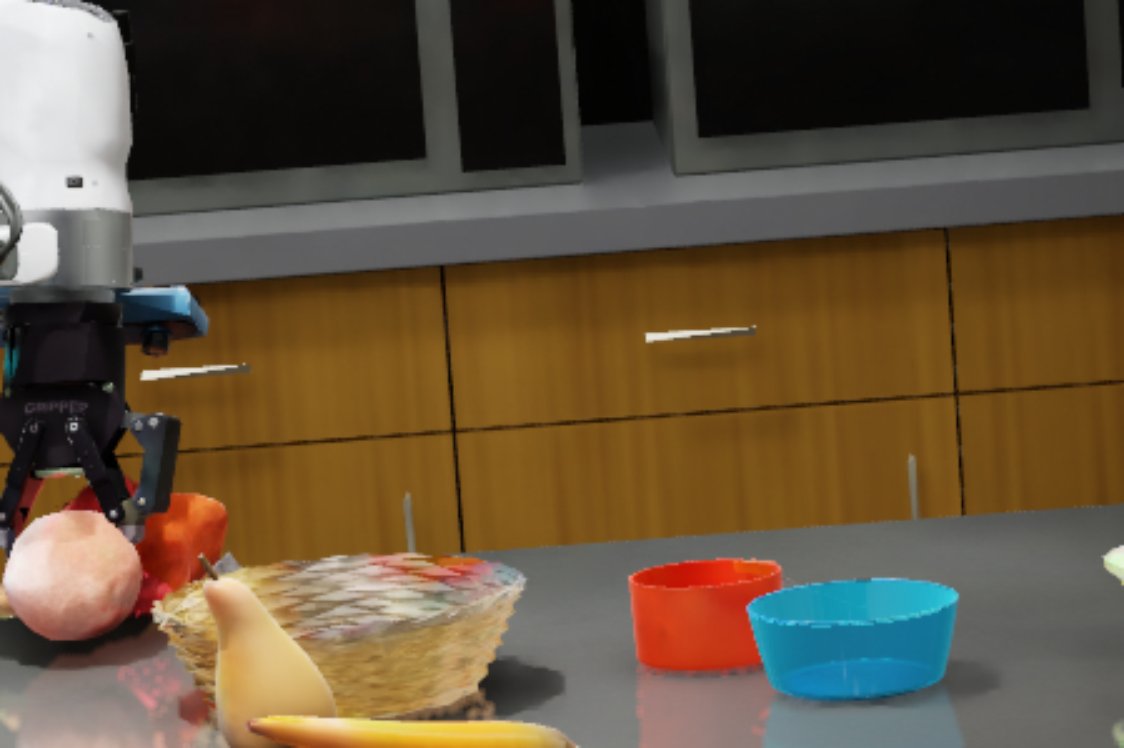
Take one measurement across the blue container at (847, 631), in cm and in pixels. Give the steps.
Actual span: about 10.7 cm
Opposite edges: (756, 640), (951, 640)
Span in pixels = 951 - 756 = 195 px
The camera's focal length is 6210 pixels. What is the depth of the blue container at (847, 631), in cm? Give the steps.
Depth = focal length * actual span / span in pixels = 6210 * 10.7 / 195 = 340.8 cm
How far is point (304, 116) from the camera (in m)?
5.609
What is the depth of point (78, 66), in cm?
366.6
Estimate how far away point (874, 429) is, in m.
5.516
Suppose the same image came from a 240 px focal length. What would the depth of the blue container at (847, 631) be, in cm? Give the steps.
Depth = focal length * actual span / span in pixels = 240 * 10.7 / 195 = 13.2 cm
